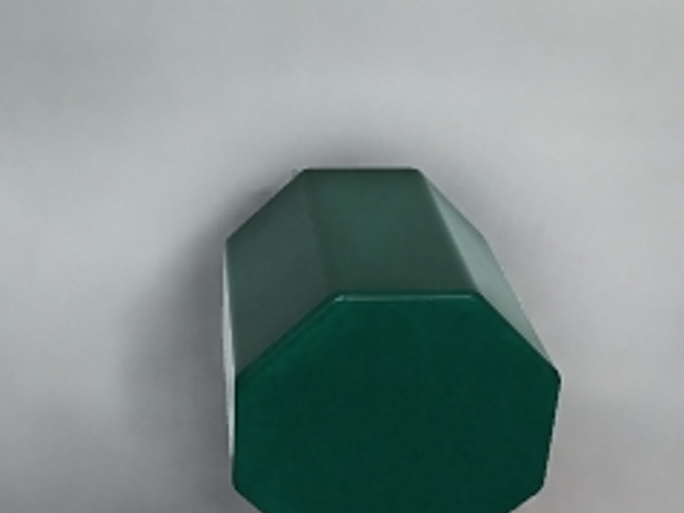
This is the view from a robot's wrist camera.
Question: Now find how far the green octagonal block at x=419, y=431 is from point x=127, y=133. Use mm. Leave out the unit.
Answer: 58

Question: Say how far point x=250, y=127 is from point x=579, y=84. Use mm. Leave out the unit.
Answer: 44

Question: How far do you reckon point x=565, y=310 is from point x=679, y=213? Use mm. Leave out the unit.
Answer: 21

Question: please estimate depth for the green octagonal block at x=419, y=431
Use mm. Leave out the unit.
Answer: 144

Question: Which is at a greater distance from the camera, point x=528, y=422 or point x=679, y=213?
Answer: point x=679, y=213

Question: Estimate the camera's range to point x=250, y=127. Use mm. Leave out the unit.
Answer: 168

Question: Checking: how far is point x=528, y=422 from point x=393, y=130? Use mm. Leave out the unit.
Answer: 47

